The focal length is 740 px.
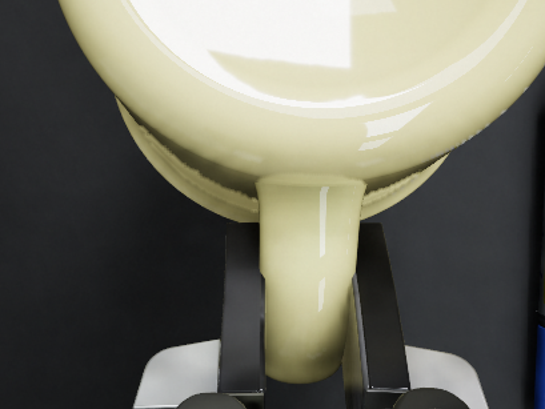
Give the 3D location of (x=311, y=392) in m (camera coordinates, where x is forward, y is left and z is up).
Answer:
(0.283, -0.015, -0.071)

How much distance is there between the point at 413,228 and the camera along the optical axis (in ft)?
0.92

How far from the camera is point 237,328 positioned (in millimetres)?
114

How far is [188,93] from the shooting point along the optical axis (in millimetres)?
106

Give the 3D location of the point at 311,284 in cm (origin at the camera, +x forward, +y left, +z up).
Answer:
(12.1, -0.6, -1.3)

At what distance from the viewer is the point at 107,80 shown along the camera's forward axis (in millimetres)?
112

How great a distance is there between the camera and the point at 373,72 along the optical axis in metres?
0.11

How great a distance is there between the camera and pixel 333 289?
122 mm

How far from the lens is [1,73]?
0.27 meters

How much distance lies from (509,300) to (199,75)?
210 millimetres

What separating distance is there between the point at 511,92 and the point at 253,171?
40 millimetres

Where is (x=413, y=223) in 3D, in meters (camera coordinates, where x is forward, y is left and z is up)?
(0.279, -0.053, -0.007)

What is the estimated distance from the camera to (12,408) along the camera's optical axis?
28.0 cm

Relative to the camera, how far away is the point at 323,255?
12.0 cm

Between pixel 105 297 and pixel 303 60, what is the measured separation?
19.0 centimetres

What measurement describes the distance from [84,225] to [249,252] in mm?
162

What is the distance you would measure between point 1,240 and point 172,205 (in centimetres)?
6.5

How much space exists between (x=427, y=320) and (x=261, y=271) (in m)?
0.17
